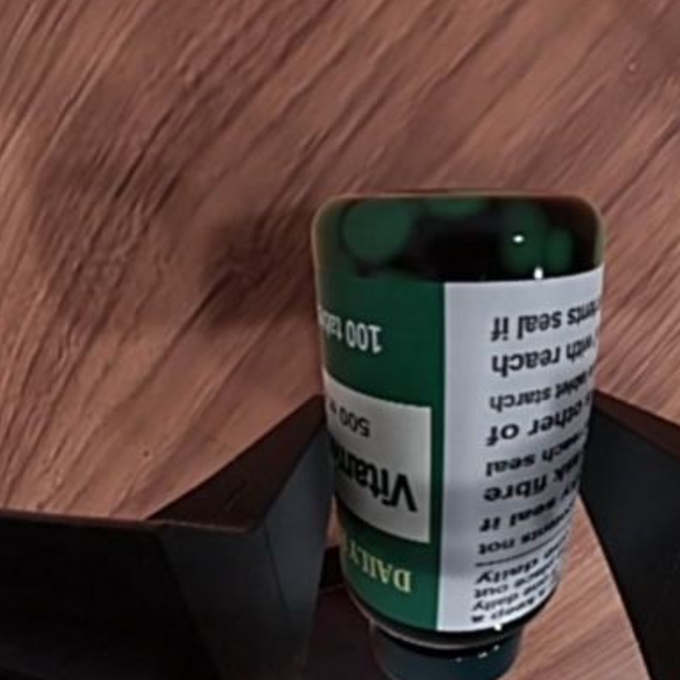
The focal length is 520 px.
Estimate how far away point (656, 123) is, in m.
0.124
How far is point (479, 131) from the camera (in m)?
0.128
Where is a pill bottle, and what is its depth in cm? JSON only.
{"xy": [459, 447], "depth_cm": 7.1}
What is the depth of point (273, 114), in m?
0.127
